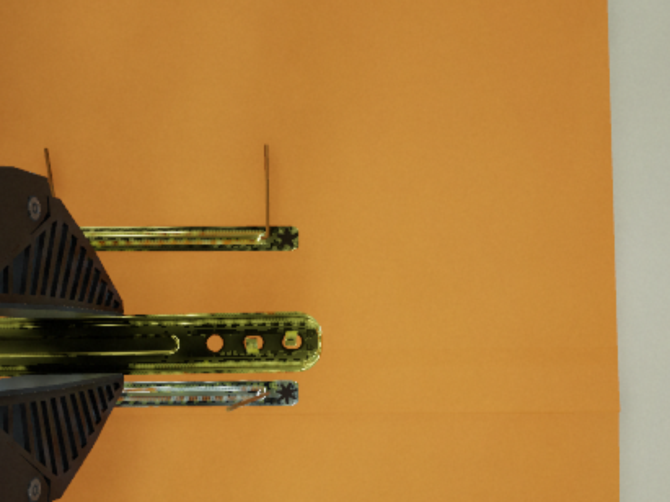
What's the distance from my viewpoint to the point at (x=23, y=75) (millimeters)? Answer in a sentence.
The camera is separated from the point at (x=23, y=75) by 302 millimetres.
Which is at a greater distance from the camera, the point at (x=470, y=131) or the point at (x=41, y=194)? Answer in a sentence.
Of the point at (x=470, y=131) and the point at (x=41, y=194), the more remote from the camera is the point at (x=470, y=131).
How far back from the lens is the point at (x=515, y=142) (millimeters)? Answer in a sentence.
Looking through the camera, the point at (x=515, y=142) is about 282 millimetres away.
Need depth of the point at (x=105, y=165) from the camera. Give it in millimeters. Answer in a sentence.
Seen from the camera, the point at (x=105, y=165) lies at a depth of 295 millimetres.
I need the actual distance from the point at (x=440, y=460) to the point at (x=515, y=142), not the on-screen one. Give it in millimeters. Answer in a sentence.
The Euclidean distance from the point at (x=440, y=460) to the point at (x=515, y=142) measures 122 millimetres.
